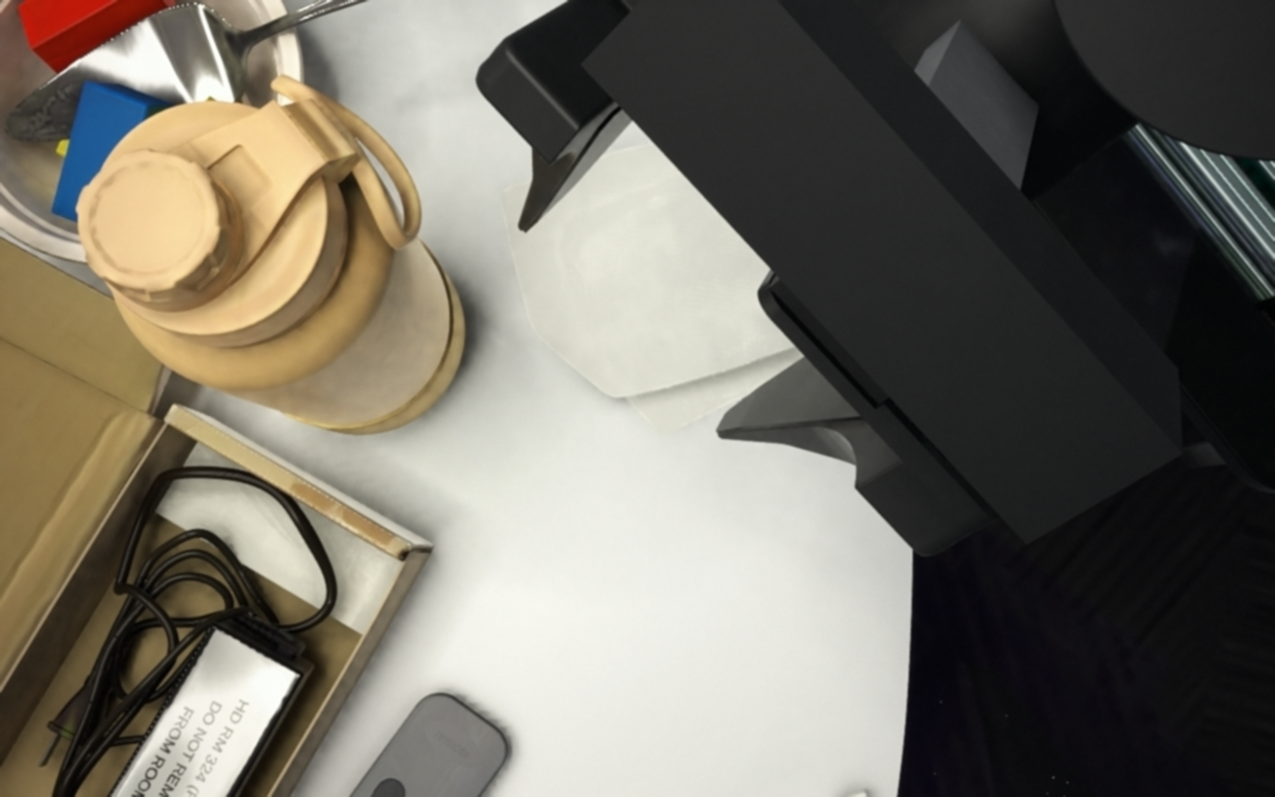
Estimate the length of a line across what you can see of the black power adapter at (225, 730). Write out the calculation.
True size ~ 4.7 cm
Edge pixels: (167, 696), (263, 753)
Size in the image = sqrt((263 - 167)**2 + (753 - 696)**2) = 112 px
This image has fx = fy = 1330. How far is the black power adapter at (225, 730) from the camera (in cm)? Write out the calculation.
Depth = focal length * true size / size in the image = 1330 * 4.7 / 112 = 55.8 cm
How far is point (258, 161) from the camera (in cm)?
37.7
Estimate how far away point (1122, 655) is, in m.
1.374
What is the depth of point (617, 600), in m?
0.605
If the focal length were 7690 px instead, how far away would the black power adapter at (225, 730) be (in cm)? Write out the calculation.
Depth = focal length * true size / size in the image = 7690 * 4.7 / 112 = 322.7 cm
